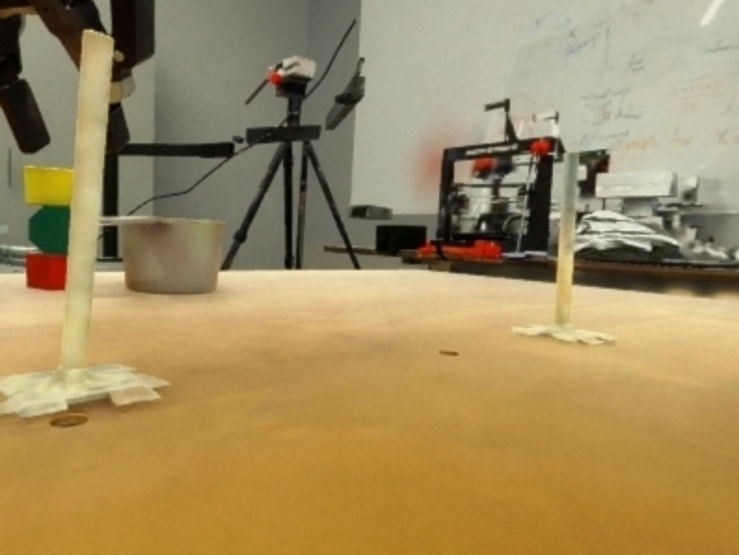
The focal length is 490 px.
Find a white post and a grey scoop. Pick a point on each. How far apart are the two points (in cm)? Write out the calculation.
White post: pixel (90, 382), depth ~ 14.5 cm
Grey scoop: pixel (196, 254), depth ~ 38.1 cm
Offset in the image plane ~ 6.0 cm
Depth offset = 38.1 - 14.5 = 23.6 cm
Distance = sqrt(offset in the image plane**2 + depth offset**2) = sqrt(6.0**2 + 23.6**2) = 24.4 cm
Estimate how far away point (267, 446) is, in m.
0.116
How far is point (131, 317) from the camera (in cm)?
27.7
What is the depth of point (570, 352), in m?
0.235
